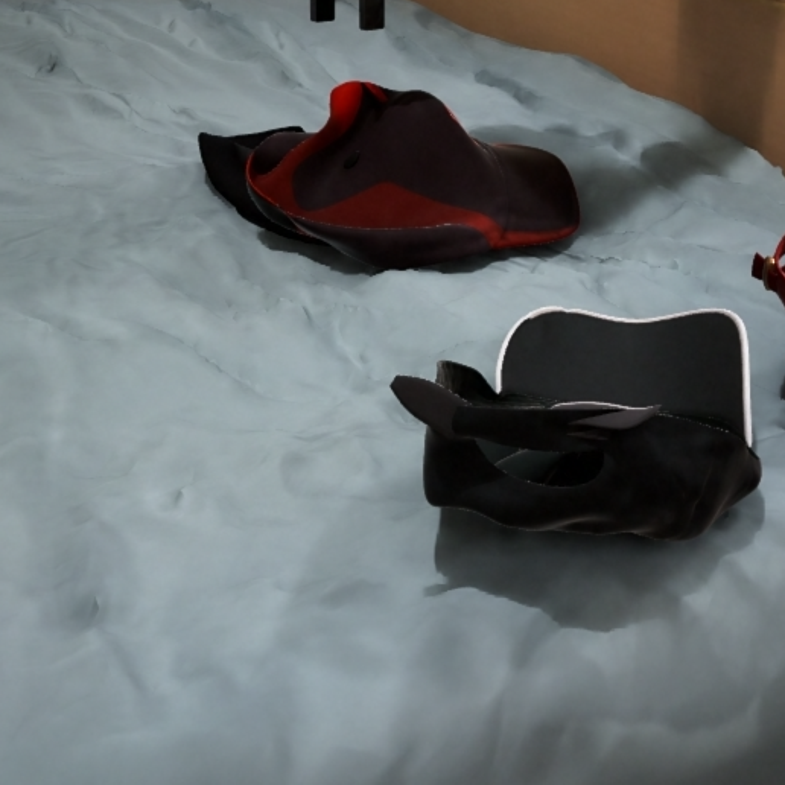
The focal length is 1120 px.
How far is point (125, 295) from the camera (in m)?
0.783
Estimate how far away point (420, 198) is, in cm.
89.4
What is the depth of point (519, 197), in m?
0.927
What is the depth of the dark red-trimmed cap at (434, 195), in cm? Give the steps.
Physical size: about 22.0 cm
Edges: (295, 132), (540, 243)
Size in the image = sqrt((540 - 295)^2 + (243 - 132)^2) = 269 px
Distance = focal length * physical size / size in the image = 1120 * 22.0 / 269 = 91.6 cm
